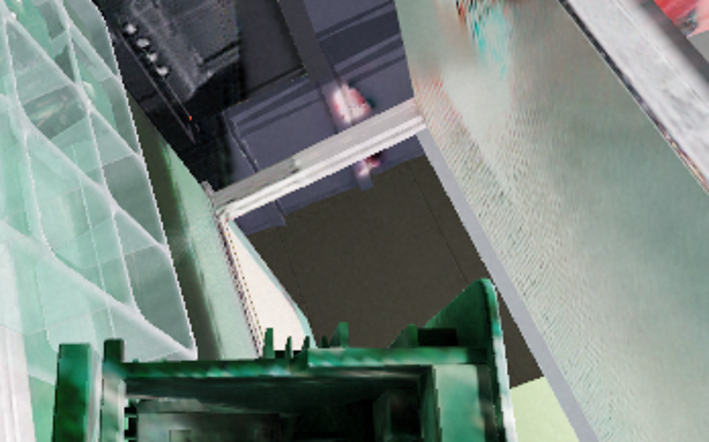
measured depth of the point at column 200, row 210 ... 41.0 inches.
est. distance the point at column 424, row 351 to the point at column 41, row 15 ... 19.0 inches.
lens-to-point at column 216, row 438 distance ... 4.4 inches.
